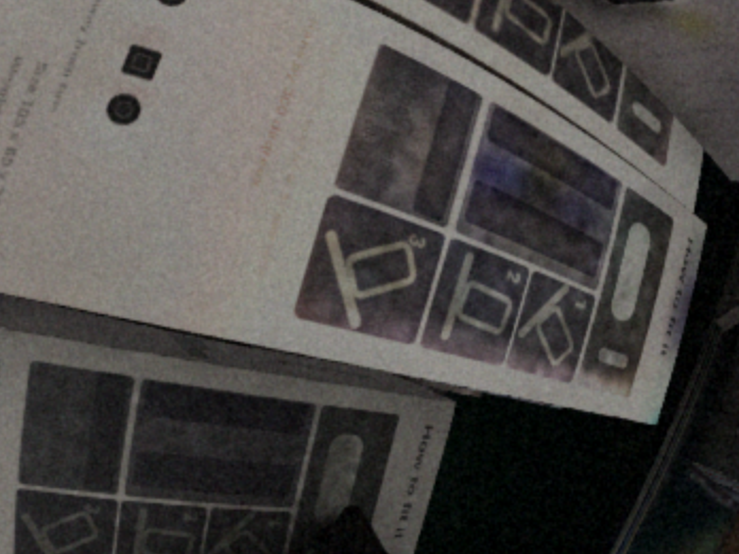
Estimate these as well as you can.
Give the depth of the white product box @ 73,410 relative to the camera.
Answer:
about 4.5 inches
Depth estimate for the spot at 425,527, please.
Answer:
about 15.0 inches
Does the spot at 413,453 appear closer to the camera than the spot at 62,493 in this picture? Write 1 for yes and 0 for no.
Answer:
0
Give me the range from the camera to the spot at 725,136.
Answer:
about 5.4 inches
